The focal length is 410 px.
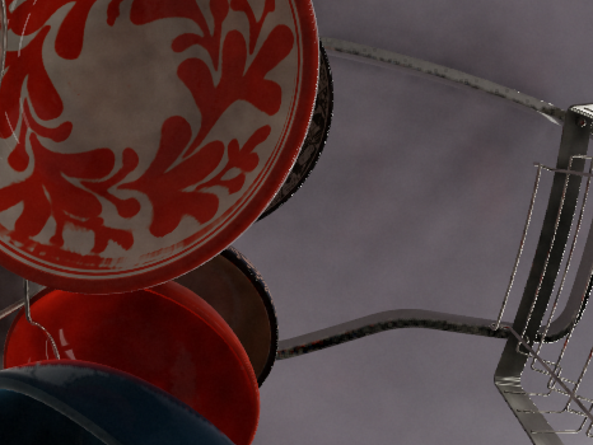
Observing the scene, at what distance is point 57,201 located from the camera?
0.381 feet

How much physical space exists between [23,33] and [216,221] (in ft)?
0.310

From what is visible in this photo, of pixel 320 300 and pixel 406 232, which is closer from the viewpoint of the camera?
pixel 406 232

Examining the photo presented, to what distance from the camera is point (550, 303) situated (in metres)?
0.449

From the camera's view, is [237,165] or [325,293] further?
[325,293]

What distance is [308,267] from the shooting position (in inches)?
17.86

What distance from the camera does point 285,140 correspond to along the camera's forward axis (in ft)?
0.317

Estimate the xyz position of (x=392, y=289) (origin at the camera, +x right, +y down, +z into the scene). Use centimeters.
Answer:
(11.1, 7.6, 46.0)

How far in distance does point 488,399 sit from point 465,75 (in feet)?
1.698

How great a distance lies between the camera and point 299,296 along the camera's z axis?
47.8 cm

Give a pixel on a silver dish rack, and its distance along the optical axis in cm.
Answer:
[507,366], 32.1 cm

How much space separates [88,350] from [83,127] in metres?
0.115

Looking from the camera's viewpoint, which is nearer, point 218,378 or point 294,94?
point 294,94

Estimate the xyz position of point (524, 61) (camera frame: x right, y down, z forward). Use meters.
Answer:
(0.204, -0.148, 0.311)

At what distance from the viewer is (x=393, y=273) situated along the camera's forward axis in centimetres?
44.8

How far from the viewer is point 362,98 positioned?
0.349 meters

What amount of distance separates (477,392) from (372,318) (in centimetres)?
36.1

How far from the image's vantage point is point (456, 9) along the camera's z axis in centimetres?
29.7
